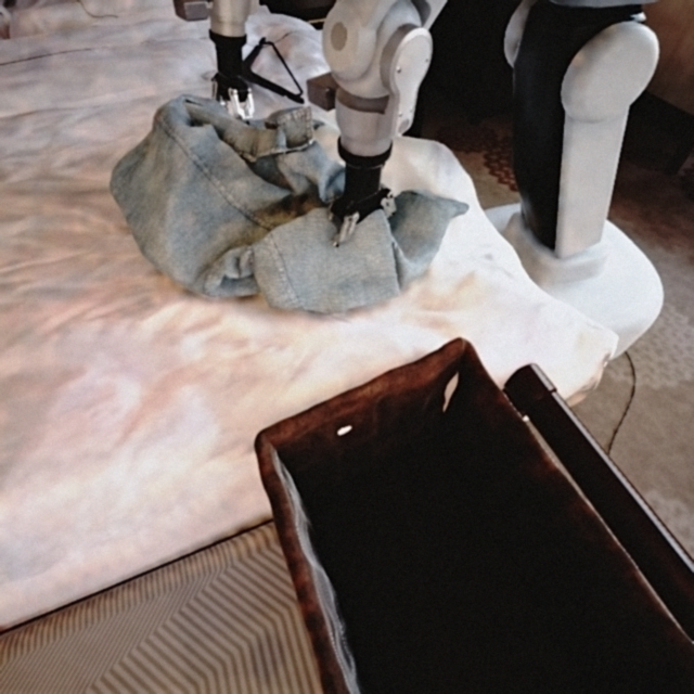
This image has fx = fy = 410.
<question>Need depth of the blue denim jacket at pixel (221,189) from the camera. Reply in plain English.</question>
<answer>Approximately 62.9cm.</answer>
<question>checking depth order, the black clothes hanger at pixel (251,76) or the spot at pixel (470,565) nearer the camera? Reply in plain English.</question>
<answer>The spot at pixel (470,565) is closer to the camera.</answer>
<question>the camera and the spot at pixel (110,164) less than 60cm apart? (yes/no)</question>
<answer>no</answer>
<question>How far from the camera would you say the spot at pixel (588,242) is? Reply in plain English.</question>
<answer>It's about 102.5cm away.</answer>
